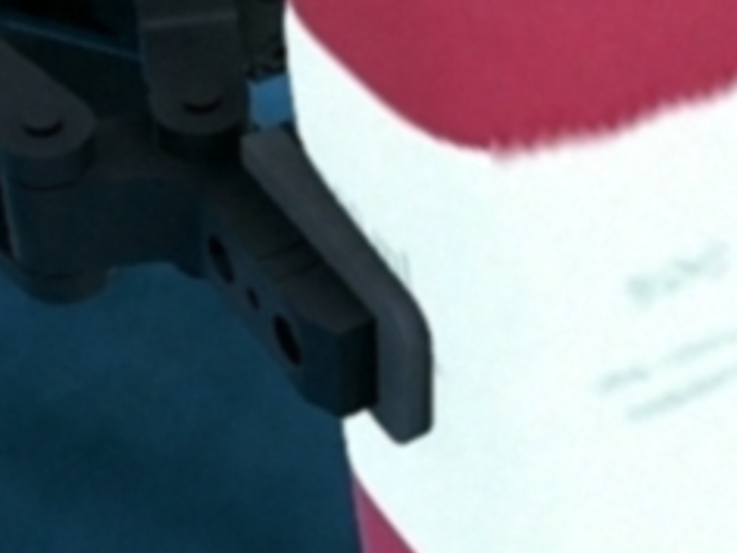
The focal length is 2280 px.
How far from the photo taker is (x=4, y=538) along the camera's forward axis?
0.415 m

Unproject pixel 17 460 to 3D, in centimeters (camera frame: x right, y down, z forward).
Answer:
(-6.5, 3.4, 43.6)

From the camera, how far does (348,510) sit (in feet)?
1.354

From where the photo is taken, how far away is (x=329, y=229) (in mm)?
261

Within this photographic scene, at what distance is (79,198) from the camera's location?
0.275 m

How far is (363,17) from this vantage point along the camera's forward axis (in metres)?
0.246

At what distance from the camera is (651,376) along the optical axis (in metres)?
0.251

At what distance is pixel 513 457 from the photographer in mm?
255

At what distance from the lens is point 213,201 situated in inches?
10.67

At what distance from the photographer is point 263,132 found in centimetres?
27.4
